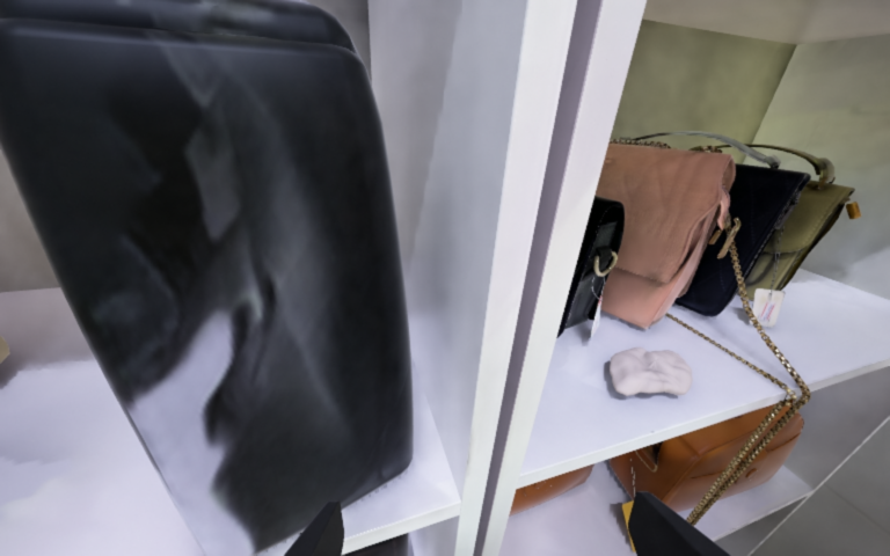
The gripper's remaining advance to be level with the surface at 52,80 is 1.1 centimeters.
Horizontally, the white cloth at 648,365 is offset from the gripper to the right.
The horizontal and vertical correction to target the surface at 174,397 is 9.5 centimeters left and 1.9 centimeters up.
The horizontal offset in the image from the tool tip to the surface at 194,132 is 6.9 centimeters left.
Only counting the approach direction, the white cloth is forward of the fingertip plane by 16.9 centimeters.
The lateral correction needed for the surface at 52,80 is to the left.
The axial distance from the jaws to the surface at 174,397 is 2.1 centimeters.
